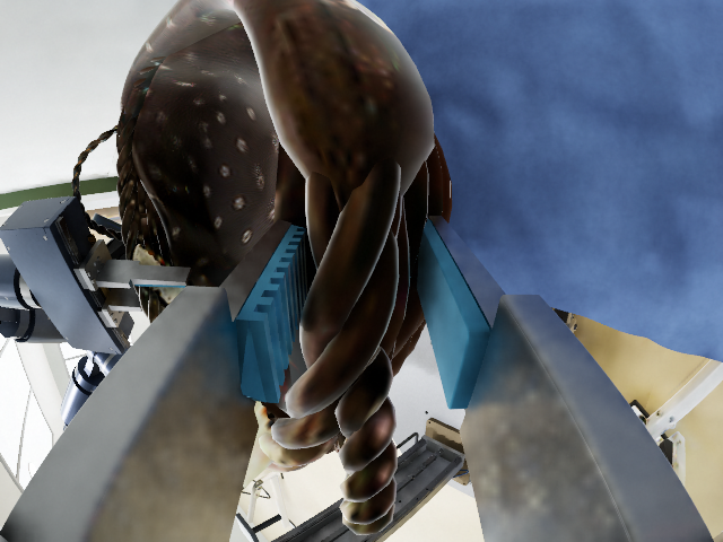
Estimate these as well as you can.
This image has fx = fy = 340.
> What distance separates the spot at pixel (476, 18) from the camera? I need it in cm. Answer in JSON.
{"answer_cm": 14.1}
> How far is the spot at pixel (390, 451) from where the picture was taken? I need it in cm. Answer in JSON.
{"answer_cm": 7.0}
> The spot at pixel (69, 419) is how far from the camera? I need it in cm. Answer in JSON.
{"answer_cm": 43.8}
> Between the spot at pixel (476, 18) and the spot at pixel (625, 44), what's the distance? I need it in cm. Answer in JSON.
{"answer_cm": 8.2}
